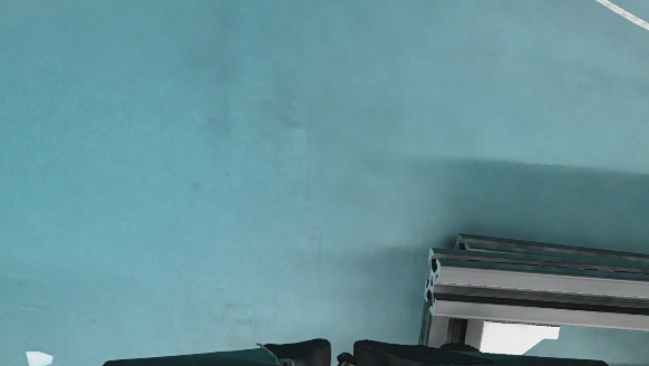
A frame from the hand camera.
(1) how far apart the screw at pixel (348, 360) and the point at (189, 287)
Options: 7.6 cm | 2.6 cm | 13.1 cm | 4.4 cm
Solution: 13.1 cm
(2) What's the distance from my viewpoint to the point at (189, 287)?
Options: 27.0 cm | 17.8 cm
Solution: 27.0 cm
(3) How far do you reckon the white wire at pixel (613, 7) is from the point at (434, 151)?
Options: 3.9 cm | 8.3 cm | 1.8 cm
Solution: 8.3 cm
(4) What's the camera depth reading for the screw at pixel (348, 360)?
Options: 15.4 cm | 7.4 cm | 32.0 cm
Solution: 15.4 cm
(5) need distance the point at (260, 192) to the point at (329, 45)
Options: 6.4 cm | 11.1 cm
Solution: 6.4 cm
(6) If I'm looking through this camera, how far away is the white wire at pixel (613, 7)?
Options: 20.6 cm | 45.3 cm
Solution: 20.6 cm
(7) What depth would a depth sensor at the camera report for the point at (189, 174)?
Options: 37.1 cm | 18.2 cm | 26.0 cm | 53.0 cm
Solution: 26.0 cm
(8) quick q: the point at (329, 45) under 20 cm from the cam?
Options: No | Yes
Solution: No
